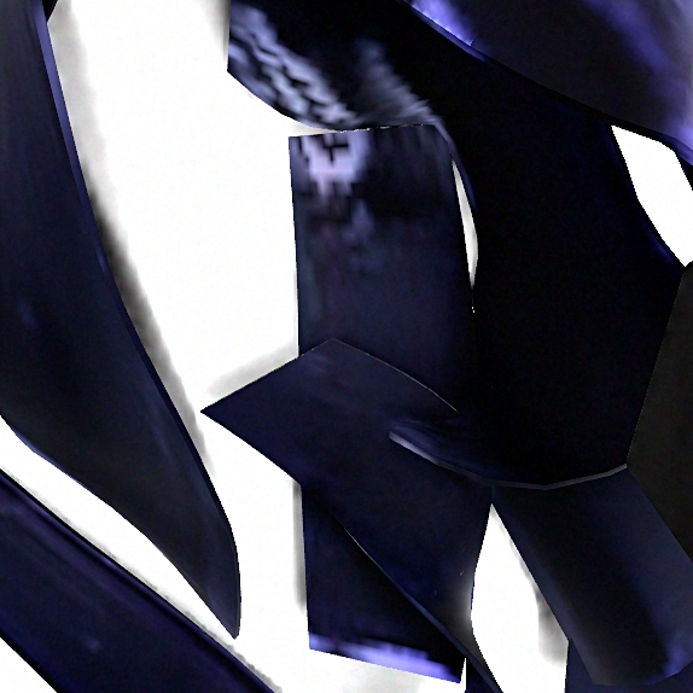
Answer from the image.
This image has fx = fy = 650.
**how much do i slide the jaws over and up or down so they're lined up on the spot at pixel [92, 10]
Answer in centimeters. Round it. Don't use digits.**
Left four centimetres / up three centimetres.

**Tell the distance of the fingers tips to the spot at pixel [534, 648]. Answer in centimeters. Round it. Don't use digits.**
Sixteen centimetres.

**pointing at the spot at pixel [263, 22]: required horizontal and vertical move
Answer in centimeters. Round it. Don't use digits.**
Left one centimetre / up three centimetres.

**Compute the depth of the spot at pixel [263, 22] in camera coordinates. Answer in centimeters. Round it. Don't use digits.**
Twelve centimetres.

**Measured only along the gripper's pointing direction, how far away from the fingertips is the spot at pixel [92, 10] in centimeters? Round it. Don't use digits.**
Nine centimetres.

